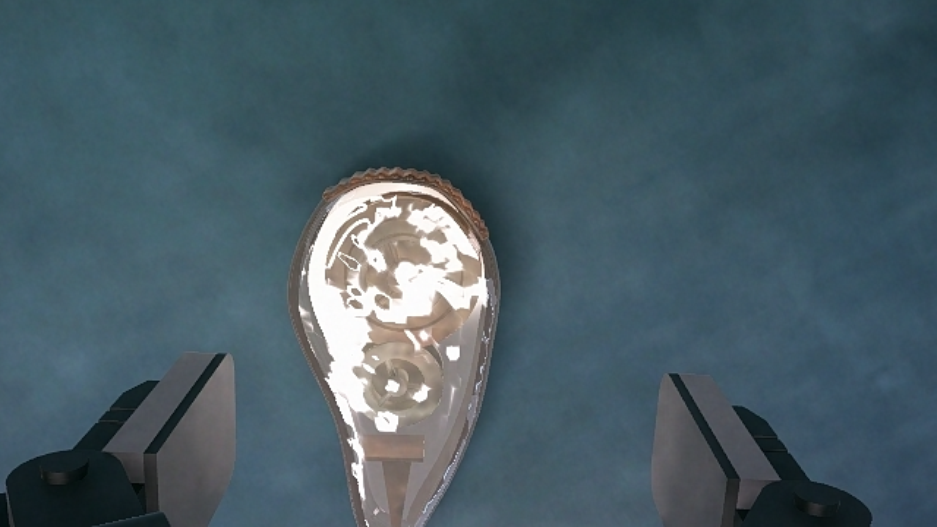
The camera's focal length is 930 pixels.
Q: Is the small teardrop-shaped container leftward or rightward of the gripper?
A: left
Q: In the hand cam, gripper up or down to aim squarely at the small teardrop-shaped container?
A: up
Q: To point directly at the spot at pixel (485,236), which way does the arm need to shift in the wrist camera view, upward or downward?
A: up
Q: Along the tool's pointing axis, how far past the tip is the small teardrop-shaped container?
A: 4.5 cm
Q: what sideways move puts the gripper in line with the spot at pixel (485,236)?
A: 0.7 cm to the right
Q: How far does the arm still need to advance before the fingertips are even with the spot at pixel (485,236)?
A: 4.9 cm
